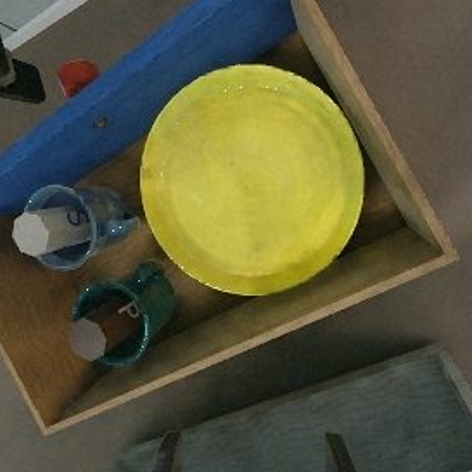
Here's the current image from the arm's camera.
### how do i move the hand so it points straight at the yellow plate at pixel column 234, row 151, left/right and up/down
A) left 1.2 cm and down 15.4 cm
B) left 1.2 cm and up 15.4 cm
B

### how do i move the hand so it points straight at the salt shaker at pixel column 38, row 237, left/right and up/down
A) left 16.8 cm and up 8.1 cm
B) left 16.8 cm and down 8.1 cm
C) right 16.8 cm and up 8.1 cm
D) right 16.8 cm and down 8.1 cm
A

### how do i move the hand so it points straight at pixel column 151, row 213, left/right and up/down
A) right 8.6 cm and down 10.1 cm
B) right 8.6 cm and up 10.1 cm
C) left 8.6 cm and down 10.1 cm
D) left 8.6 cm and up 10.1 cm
D

